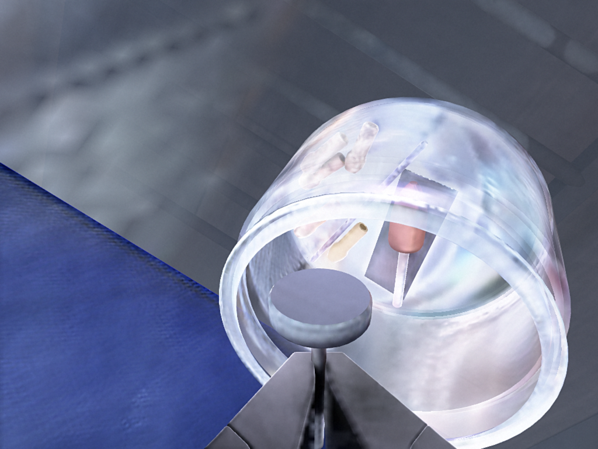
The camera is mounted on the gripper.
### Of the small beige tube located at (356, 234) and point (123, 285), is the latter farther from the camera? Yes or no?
Yes.

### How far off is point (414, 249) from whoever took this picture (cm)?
12.9 cm.

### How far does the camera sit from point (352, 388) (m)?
0.080 m.

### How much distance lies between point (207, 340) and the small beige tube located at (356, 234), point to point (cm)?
6.9 cm.

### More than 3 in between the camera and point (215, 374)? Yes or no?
Yes.

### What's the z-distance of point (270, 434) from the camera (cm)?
6.4 cm.

